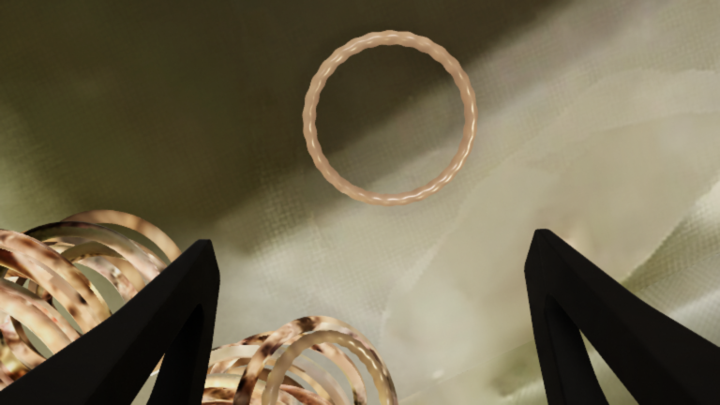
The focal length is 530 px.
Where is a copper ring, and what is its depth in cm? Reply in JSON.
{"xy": [387, 37], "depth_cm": 16.0}
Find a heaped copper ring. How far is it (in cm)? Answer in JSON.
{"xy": [20, 261], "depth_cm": 13.9}
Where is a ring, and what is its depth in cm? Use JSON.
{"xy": [48, 332], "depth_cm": 13.1}
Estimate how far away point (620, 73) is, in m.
0.169
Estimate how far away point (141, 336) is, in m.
0.086
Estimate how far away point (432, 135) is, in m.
0.175
